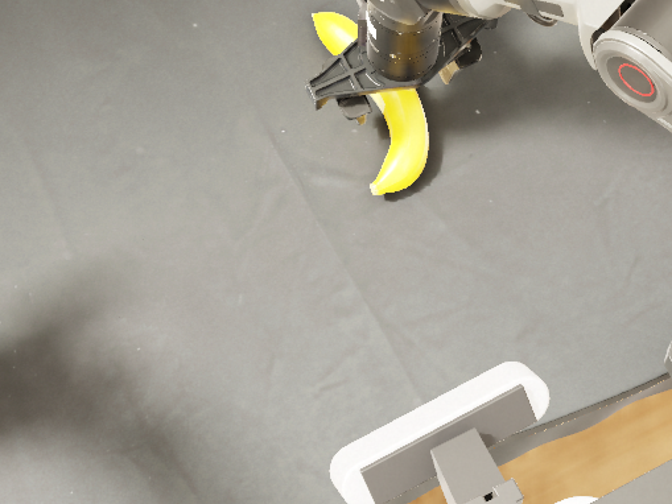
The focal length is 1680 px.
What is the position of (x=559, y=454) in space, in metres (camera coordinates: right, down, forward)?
(0.280, 0.254, 2.103)

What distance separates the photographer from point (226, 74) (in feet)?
4.828

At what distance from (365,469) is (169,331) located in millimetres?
539

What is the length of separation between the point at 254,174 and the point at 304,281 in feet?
0.351

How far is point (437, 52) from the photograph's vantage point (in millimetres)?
1323

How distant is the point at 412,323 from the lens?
138.5cm

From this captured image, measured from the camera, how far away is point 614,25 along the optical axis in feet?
3.290

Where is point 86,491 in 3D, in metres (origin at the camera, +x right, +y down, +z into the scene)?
(-0.199, 0.191, 1.341)

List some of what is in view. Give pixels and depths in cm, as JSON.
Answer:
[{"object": "yellow banana", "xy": [416, 141], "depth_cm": 140.7}]

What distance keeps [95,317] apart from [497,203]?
350 mm

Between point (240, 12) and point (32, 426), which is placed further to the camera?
point (240, 12)

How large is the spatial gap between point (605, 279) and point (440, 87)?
0.223 metres

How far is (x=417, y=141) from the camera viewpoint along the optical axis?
1.407 meters

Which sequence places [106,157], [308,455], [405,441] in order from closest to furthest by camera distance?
[405,441]
[308,455]
[106,157]

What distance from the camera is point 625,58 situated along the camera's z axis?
0.989m

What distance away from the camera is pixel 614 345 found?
137.4 cm

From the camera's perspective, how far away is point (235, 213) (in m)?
1.424

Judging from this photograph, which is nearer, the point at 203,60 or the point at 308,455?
the point at 308,455
